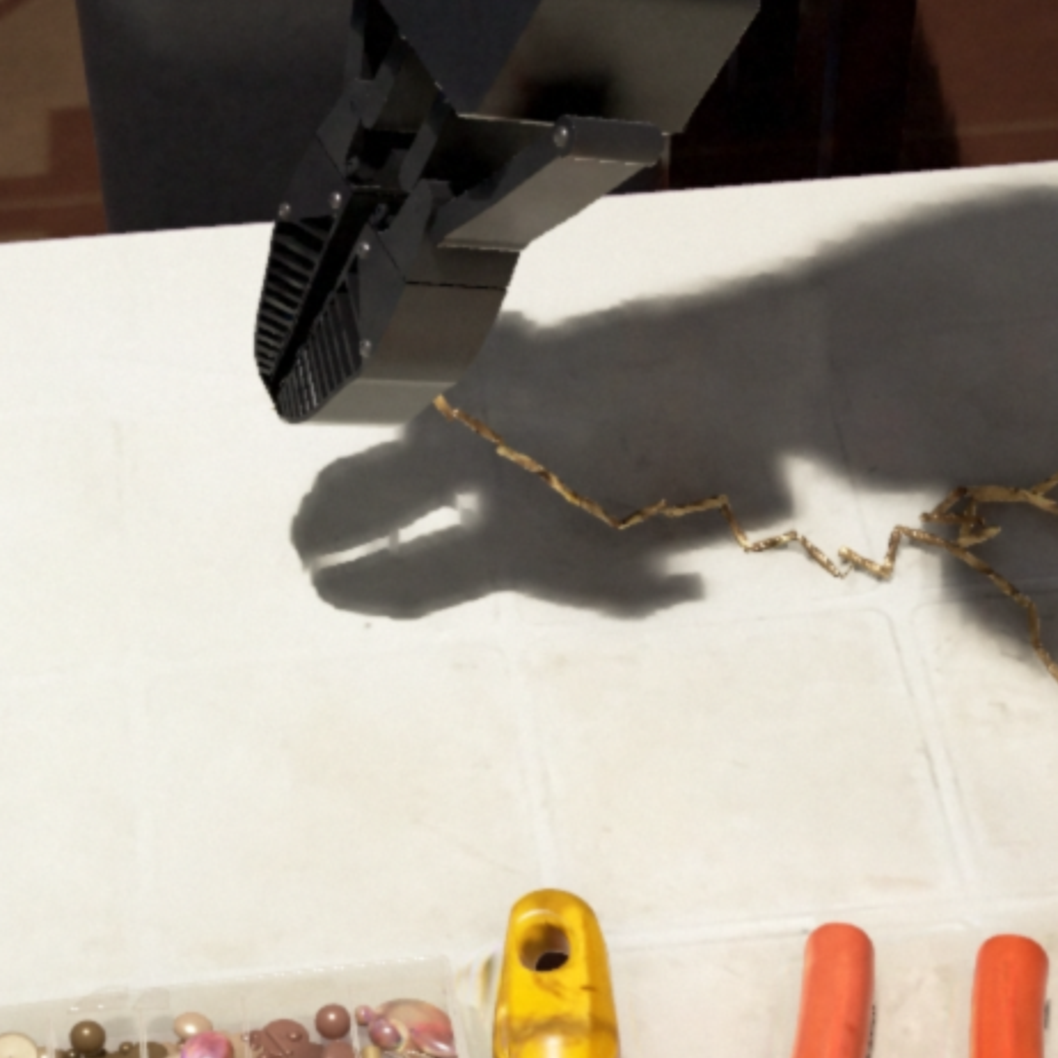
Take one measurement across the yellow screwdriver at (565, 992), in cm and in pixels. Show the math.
Actual span ≈ 2.4 cm
Edge pixels: (497, 992), (613, 992)
Span in the image = 613 - 497 = 116 px
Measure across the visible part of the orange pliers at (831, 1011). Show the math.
Actual span ≈ 1.5 cm
Edge pixels: (799, 1007), (871, 1018)
Span in the image = √((871 - 799)² + (1018 - 1007)²) = 73 px
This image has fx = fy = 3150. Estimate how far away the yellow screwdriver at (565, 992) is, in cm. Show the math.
Depth = focal length × actual span / span in the image = 3150 × 2.4 / 116 = 65.2 cm
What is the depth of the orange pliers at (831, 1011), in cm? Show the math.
Depth = focal length × actual span / span in the image = 3150 × 1.5 / 73 = 64.7 cm
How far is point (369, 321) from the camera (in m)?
0.695
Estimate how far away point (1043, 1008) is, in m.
0.660
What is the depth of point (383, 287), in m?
0.690
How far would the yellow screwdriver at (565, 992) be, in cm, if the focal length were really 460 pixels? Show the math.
Depth = focal length × actual span / span in the image = 460 × 2.4 / 116 = 9.5 cm
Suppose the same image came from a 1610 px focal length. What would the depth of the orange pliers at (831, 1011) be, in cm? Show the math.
Depth = focal length × actual span / span in the image = 1610 × 1.5 / 73 = 33.1 cm
